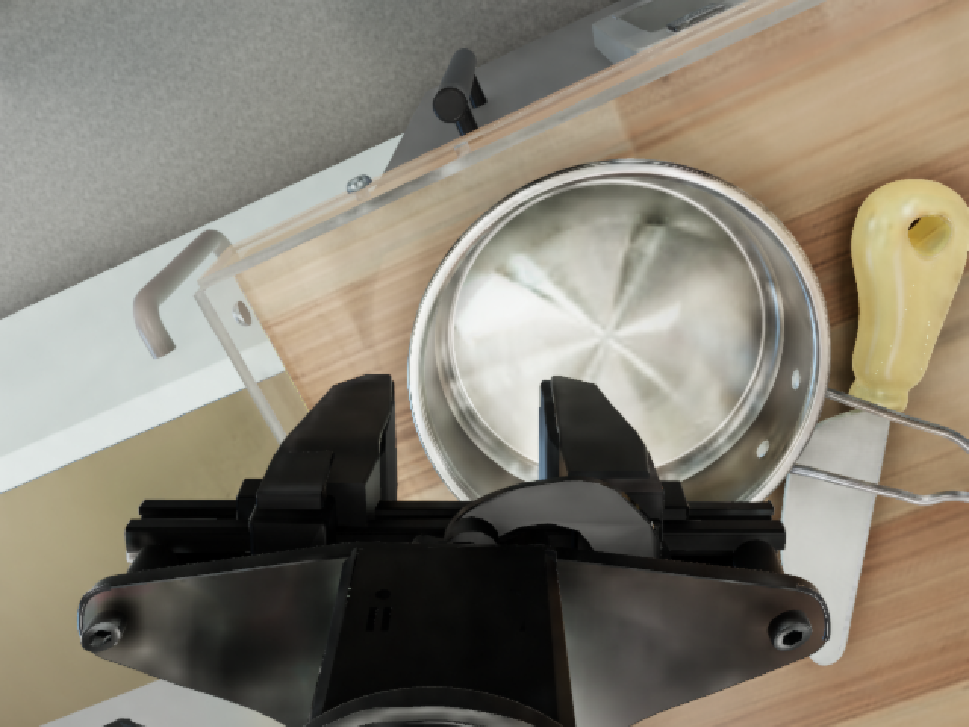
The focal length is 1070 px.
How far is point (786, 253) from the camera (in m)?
0.233
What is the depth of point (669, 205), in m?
0.257
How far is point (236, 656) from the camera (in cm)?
14.5
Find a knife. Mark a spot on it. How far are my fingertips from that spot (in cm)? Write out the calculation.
Where the fingertips would meet: at (465, 422), depth ≈ 20.5 cm
Knife: at (903, 299), depth ≈ 24.9 cm
Ahead = object depth − fingertip depth = 24.9 − 20.5 = 4.4 cm
Right of the fingertips ≈ 10.1 cm
Down from the fingertips ≈ -2.6 cm
Straight-line distance = √(ahead² + right² + down²) = √(4.4² + 10.1² + (-2.6)²) = 11.3 cm
